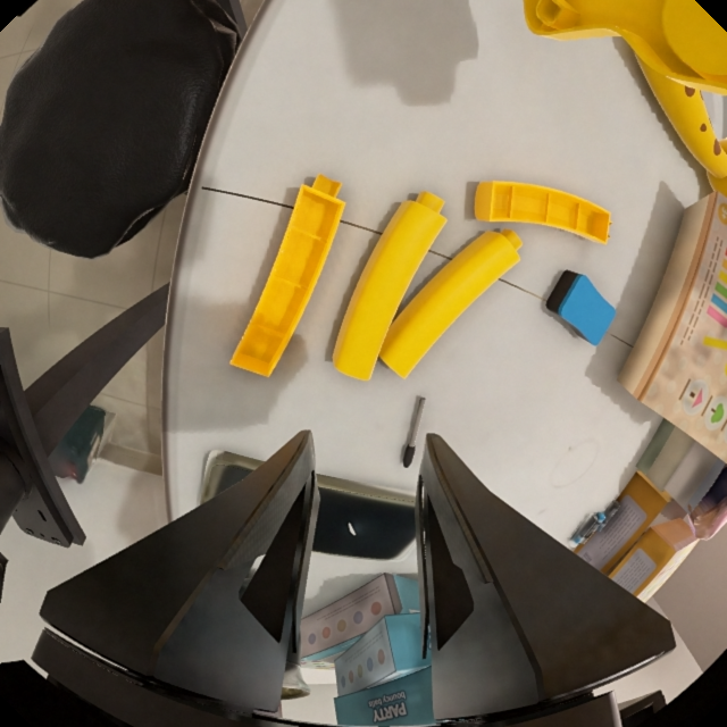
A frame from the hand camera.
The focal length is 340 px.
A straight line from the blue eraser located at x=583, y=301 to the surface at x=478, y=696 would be 20.3 cm long.
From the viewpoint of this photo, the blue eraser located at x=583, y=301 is 17.3 cm away.
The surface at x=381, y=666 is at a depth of 20.0 cm.
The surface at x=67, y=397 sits 23.1 cm from the camera.
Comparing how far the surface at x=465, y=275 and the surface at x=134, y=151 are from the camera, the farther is the surface at x=134, y=151.
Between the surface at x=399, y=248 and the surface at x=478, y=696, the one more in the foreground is the surface at x=478, y=696.
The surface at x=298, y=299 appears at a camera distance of 15.8 cm.
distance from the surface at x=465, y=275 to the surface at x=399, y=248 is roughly 3.6 cm
